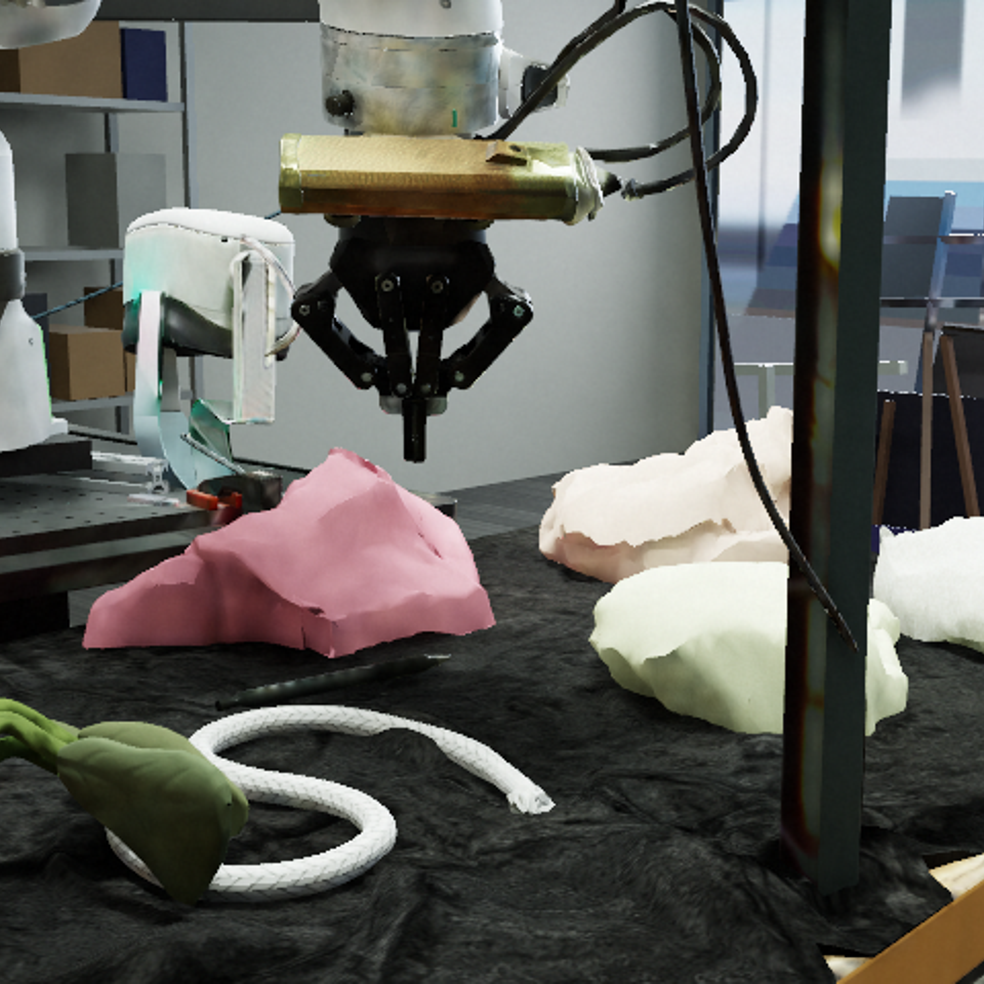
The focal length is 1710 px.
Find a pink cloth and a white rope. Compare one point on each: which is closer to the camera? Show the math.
Pink cloth: at (394, 577), depth ≈ 102.0 cm
White rope: at (349, 802), depth ≈ 71.9 cm
Depths: 71.9 < 102.0
Closer: white rope
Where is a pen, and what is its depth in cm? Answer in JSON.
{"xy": [306, 689], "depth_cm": 89.6}
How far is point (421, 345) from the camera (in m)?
0.89
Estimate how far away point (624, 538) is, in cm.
115.6
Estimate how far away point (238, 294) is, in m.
1.24
